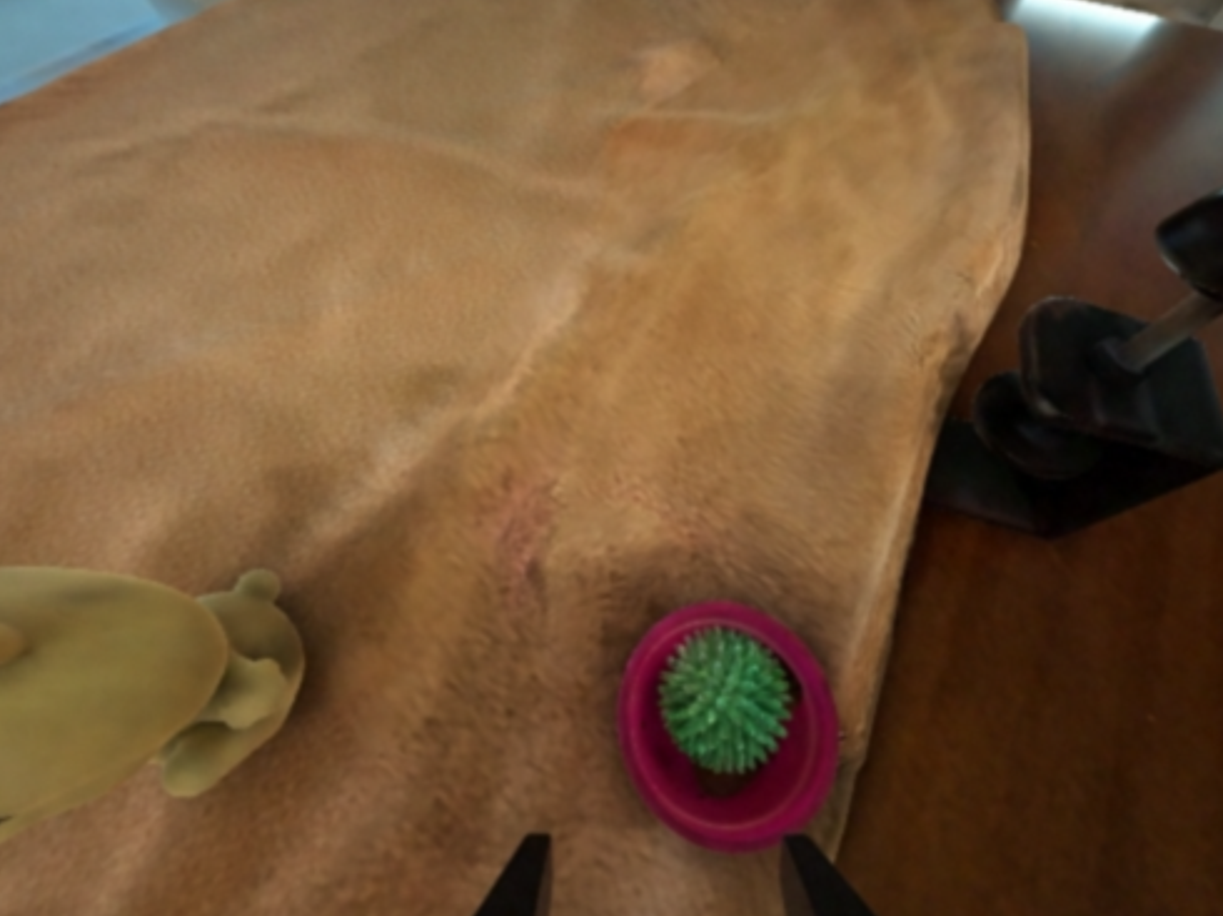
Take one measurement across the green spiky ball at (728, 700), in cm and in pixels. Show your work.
Physical size ~ 3.7 cm
Edge pixels: (658, 700), (791, 700)
Size in pixels = 791 - 658 = 133 px
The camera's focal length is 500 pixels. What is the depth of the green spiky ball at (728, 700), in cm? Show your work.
Distance = focal length * physical size / size in pixels = 500 * 3.7 / 133 = 13.9 cm
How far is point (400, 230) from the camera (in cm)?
27.9
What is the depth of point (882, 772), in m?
0.160
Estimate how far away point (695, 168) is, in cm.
30.3
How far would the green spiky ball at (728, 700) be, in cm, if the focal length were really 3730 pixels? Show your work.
Distance = focal length * physical size / size in pixels = 3730 * 3.7 / 133 = 103.8 cm
